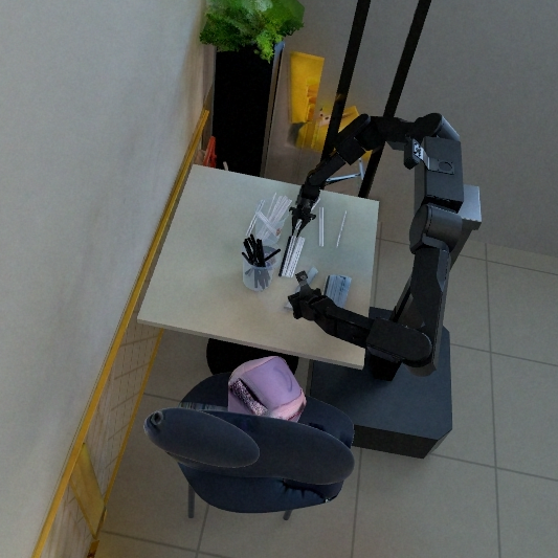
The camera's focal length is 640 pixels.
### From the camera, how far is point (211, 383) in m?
2.40 m

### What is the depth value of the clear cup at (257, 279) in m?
2.25 m

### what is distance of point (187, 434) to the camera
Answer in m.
1.70 m

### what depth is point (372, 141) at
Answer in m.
2.33 m

